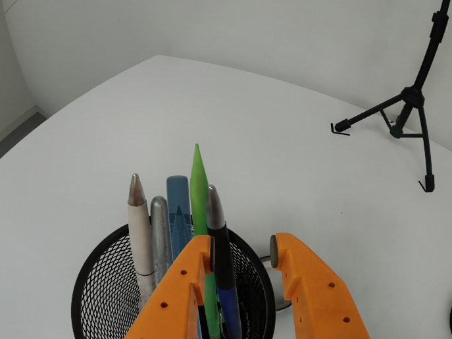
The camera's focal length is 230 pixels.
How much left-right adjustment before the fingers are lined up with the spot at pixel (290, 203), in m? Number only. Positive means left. -0.056
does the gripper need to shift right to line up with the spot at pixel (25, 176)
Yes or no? No
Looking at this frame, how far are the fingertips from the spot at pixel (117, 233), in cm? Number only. 7.0
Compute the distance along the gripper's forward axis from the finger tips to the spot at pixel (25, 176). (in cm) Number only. 16.7
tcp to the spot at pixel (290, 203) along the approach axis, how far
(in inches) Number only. 5.1
